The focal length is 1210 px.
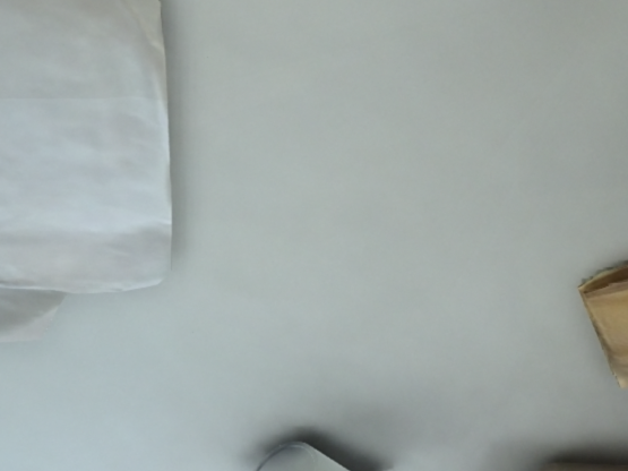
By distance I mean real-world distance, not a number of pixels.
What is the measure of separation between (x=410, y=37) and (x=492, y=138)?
0.151 ft

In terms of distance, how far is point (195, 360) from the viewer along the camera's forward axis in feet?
1.370

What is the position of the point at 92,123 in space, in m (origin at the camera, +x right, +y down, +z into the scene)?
(-0.059, -0.029, 0.316)

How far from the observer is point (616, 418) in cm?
45.9

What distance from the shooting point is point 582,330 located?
0.412m

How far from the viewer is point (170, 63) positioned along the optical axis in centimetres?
30.8

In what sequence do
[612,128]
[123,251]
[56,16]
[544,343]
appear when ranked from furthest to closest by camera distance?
[544,343], [123,251], [612,128], [56,16]

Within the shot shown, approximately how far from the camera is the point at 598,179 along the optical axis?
351 mm

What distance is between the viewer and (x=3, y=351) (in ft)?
1.341

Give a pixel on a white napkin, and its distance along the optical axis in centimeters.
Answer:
[36, 80], 30.4 centimeters

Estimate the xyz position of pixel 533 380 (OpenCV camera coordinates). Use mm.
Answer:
(78, 51, 436)

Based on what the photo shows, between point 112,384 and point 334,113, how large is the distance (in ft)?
0.505

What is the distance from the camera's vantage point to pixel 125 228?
0.351 meters

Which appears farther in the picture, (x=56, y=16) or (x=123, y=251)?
(x=123, y=251)

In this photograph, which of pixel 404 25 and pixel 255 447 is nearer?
pixel 404 25

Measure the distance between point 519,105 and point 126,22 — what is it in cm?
10.8

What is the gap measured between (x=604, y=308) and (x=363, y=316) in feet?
0.252

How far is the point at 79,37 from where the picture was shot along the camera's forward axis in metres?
0.294
